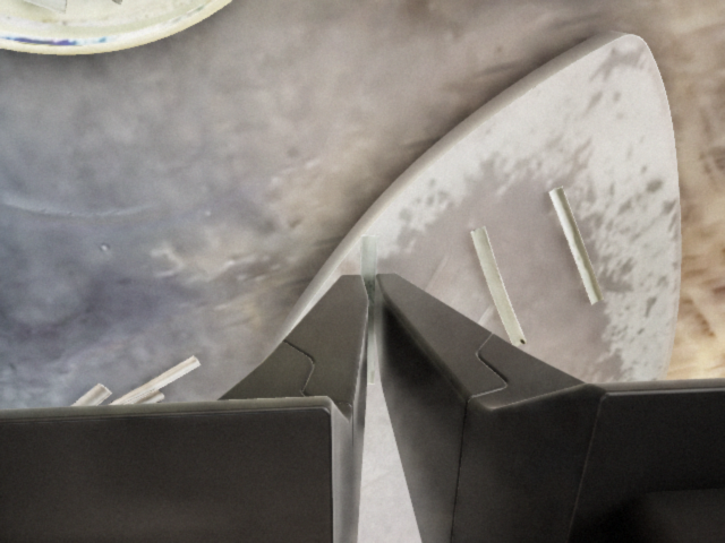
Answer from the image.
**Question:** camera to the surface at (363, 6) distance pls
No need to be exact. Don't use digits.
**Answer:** eleven centimetres

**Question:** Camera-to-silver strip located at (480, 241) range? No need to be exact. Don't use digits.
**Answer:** thirteen centimetres

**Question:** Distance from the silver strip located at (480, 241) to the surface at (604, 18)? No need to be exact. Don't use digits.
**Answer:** five centimetres

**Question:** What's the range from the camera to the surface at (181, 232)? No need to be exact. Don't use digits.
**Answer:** thirteen centimetres

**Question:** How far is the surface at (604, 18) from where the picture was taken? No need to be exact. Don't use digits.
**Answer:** twelve centimetres

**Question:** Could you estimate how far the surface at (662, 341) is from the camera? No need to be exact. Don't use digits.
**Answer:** fifteen centimetres

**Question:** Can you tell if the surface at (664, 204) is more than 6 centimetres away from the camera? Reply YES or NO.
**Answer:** YES

